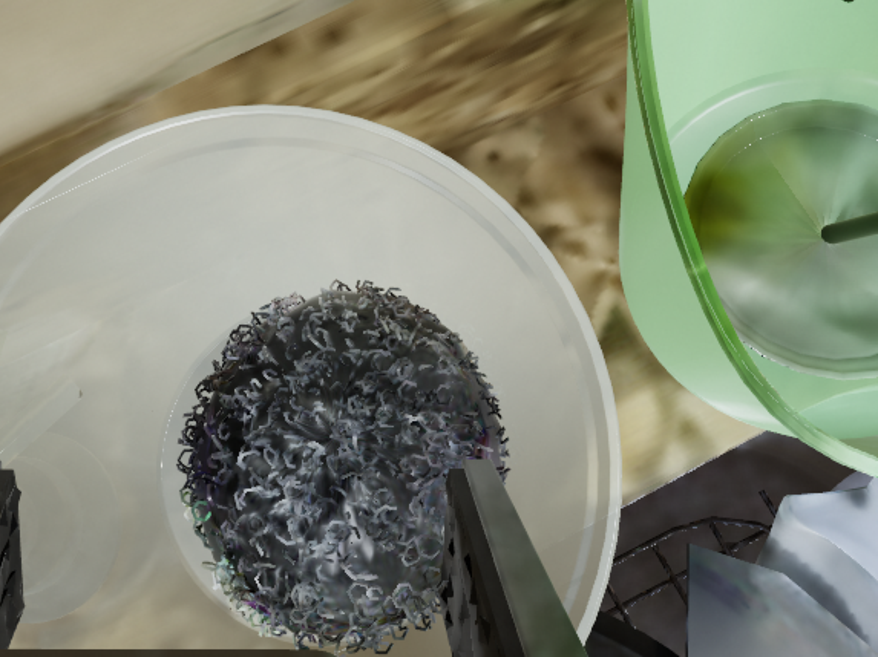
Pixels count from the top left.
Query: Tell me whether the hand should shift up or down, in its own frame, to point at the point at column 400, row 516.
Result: Down.
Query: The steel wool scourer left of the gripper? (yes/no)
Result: No.
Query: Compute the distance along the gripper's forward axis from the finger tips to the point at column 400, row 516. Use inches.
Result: ~2.8 in.
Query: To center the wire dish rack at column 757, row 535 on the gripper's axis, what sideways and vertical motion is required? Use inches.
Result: 8.0 in right, 6.3 in down.
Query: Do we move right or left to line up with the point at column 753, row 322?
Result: Right.
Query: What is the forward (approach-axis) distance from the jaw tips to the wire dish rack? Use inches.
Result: ~10.5 in.
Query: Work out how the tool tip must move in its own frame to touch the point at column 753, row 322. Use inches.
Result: 4.8 in right, 0.4 in down, 4.5 in forward.
